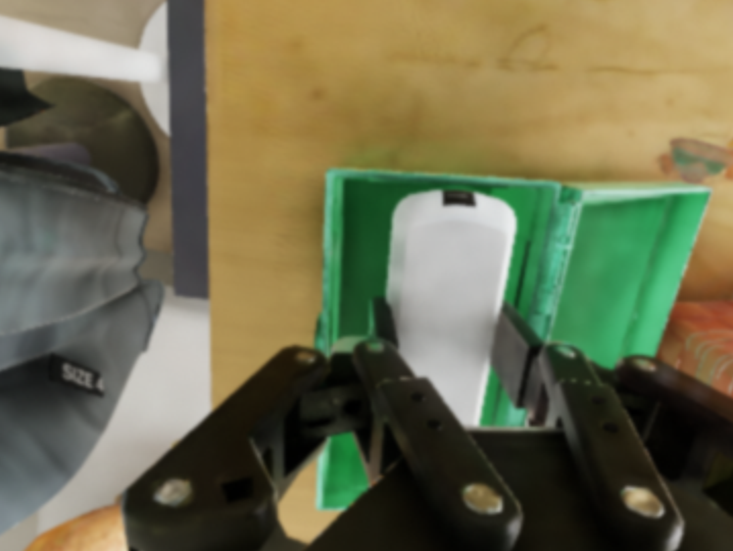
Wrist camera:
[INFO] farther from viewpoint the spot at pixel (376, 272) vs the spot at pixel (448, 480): The spot at pixel (376, 272).
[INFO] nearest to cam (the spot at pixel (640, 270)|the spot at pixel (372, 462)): The spot at pixel (372, 462).
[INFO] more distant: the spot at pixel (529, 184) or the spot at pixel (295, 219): The spot at pixel (295, 219).
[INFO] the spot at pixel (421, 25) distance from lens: 18.8cm.
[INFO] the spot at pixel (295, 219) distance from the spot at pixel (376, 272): 4.4cm.
